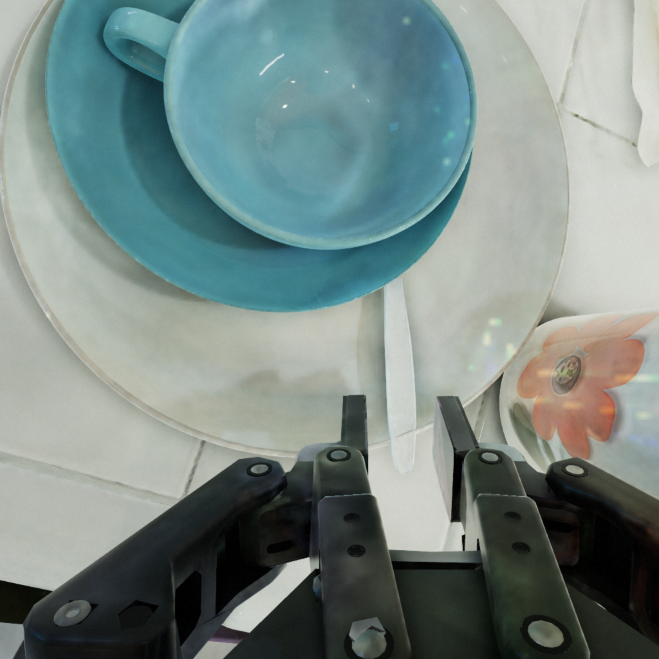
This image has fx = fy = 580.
would 2.7 in of forward travel leave the gripper short of pixel (281, 335)
a. Yes
b. No
b
What translation, sideways and vertical only, points the jaws at pixel (281, 335)?
a. right by 1.7 in, up by 0.5 in
b. left by 1.7 in, up by 0.5 in
b
How do I get my jaws over to pixel (22, 327)? Need all three directions.
a. right by 5.4 in, down by 0.9 in, forward by 1.3 in
b. left by 5.4 in, up by 0.9 in, forward by 1.3 in
c. right by 5.4 in, up by 0.9 in, forward by 1.3 in
d. left by 5.4 in, down by 0.9 in, forward by 1.3 in
b
